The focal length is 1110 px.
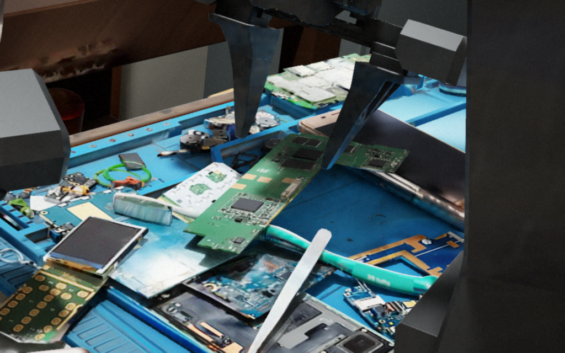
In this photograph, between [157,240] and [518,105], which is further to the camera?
[157,240]

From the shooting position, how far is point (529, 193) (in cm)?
30.7

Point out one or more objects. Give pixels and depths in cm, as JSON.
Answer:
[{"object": "large green circuit board", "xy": [265, 202], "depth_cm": 65.6}, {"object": "keypad circuit board", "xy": [38, 312], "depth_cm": 56.1}]

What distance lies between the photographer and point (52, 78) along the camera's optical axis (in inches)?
40.52

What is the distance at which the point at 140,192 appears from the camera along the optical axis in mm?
680

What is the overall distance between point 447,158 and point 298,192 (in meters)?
0.14

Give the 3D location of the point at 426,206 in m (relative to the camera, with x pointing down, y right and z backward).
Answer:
(0.019, 0.092, -0.715)

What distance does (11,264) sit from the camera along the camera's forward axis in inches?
23.79

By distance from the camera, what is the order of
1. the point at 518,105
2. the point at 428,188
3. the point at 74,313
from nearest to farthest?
the point at 518,105, the point at 74,313, the point at 428,188

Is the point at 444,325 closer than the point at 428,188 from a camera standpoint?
Yes

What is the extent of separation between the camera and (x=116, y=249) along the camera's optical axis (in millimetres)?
602

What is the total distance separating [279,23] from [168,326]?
2.336 ft

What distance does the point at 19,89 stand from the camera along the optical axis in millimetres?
532

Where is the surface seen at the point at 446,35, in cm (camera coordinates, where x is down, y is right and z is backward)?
(-7.9, 9.2, -62.7)

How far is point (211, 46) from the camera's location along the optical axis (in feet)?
8.59

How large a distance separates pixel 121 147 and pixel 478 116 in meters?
0.46

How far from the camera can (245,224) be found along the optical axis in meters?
0.63
